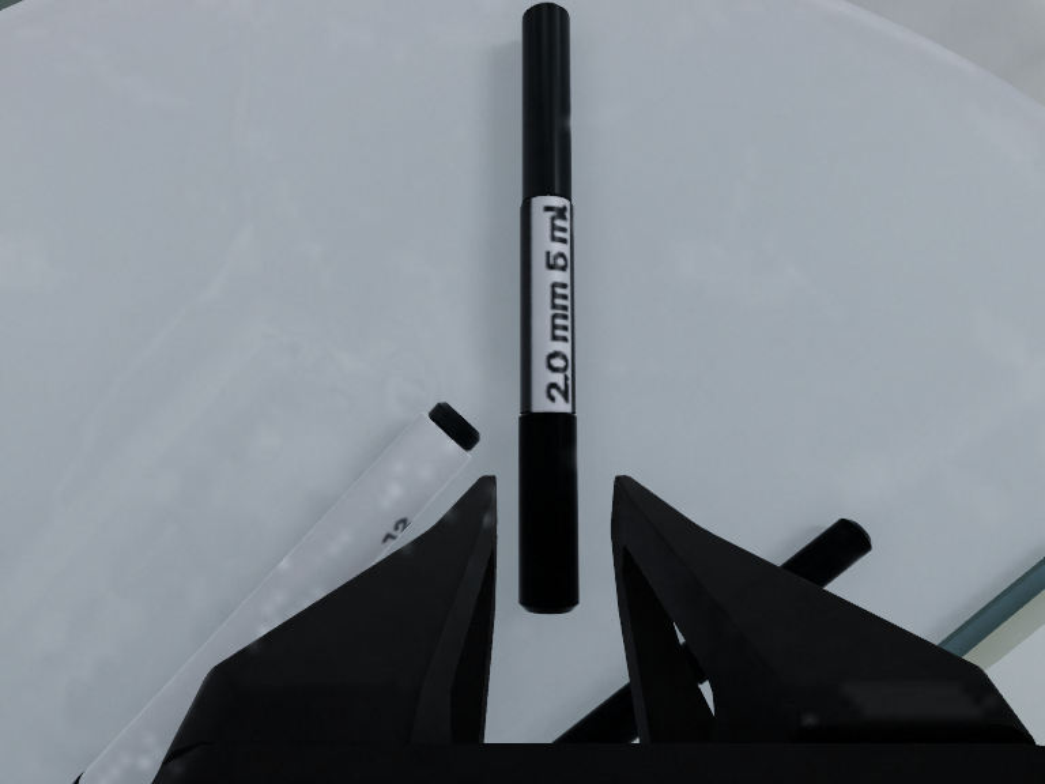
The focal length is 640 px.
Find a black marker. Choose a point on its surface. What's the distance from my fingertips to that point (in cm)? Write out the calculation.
Where the fingertips would meet: pixel (554, 501), depth ~ 13.0 cm
Black marker: pixel (550, 214), depth ~ 14.4 cm
Ahead = object depth - fingertip depth = 14.4 - 13.0 = 1.4 cm
Right of the fingertips ~ 0.0 cm
Down from the fingertips ~ -6.2 cm
Straight-line distance = sqrt(ahead**2 + right**2 + down**2) = sqrt(1.4**2 + 0.0**2 + (-6.2)**2) = 6.4 cm
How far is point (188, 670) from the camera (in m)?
0.130
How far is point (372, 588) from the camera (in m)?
0.072
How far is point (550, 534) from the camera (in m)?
0.134
